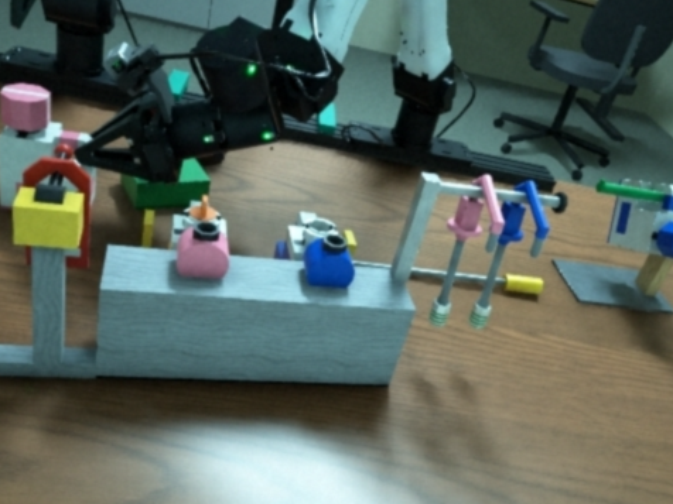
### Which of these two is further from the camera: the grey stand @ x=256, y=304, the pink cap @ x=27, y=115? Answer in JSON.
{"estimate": "pink cap"}

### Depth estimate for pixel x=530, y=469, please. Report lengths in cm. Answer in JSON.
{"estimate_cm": 56.6}

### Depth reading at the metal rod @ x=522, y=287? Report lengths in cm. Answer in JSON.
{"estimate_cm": 79.3}

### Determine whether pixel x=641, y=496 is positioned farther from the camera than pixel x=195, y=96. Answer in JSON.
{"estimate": false}

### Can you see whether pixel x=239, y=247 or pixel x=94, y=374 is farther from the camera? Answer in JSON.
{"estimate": "pixel x=239, y=247"}

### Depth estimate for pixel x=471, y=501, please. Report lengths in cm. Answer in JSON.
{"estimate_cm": 52.4}

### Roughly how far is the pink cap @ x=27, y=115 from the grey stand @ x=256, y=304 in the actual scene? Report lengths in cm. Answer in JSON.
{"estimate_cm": 31.8}

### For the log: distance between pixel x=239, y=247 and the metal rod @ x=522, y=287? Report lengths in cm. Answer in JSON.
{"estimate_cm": 33.4}

